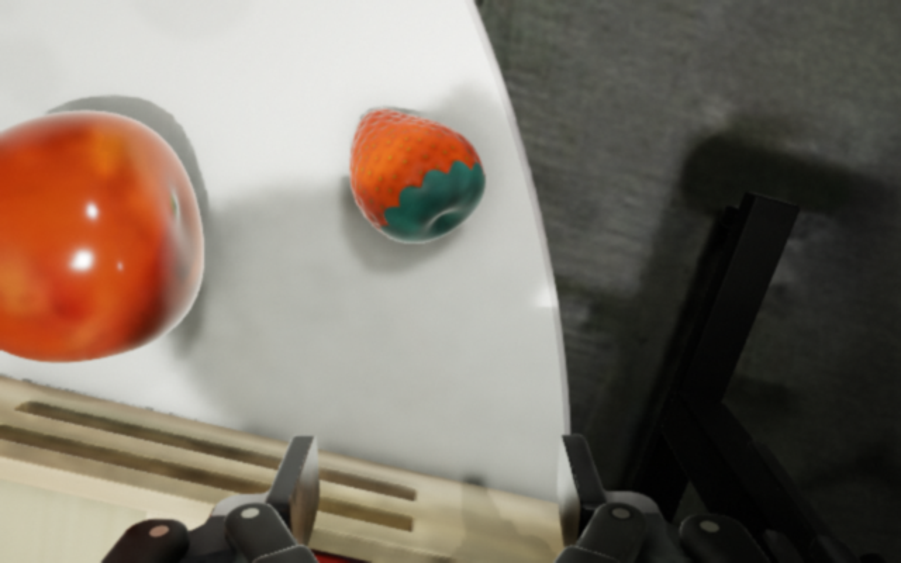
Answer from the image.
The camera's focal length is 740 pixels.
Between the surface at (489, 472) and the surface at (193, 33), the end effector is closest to the surface at (489, 472).
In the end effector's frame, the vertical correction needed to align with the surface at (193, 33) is 122mm up.
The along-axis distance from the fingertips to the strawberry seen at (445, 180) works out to 33mm.
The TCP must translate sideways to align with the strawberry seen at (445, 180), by 2mm right.
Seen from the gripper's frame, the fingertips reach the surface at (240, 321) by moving 78mm left, 16mm up and 73mm forward.
